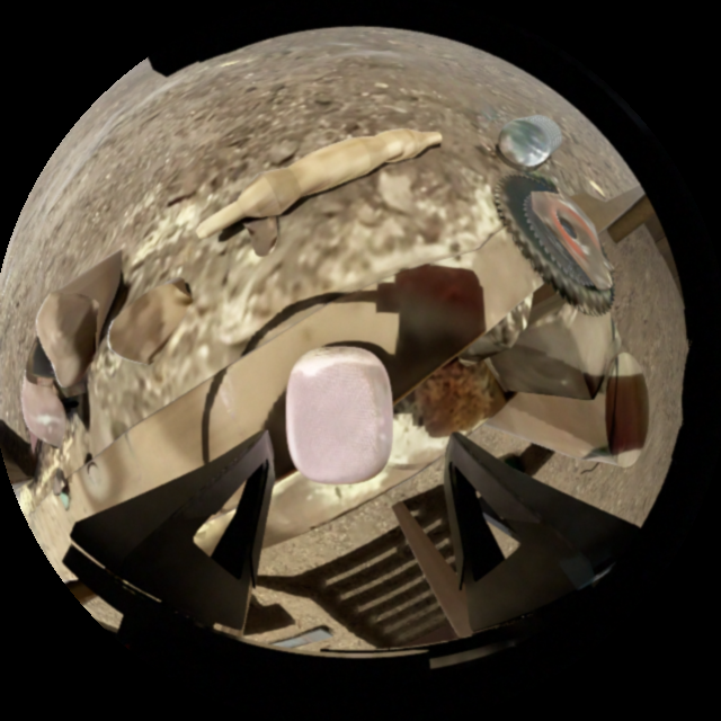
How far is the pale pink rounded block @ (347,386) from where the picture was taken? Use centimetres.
I'd estimate 10.6 centimetres.

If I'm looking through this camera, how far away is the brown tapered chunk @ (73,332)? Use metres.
It's about 0.107 metres away.

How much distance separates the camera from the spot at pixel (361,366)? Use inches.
About 4.3 inches from the camera.

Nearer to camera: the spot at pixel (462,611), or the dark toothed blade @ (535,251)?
I'd say the dark toothed blade @ (535,251).

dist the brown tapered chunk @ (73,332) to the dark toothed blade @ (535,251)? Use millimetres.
387 millimetres or so.

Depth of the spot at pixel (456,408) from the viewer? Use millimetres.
I'd estimate 289 millimetres.

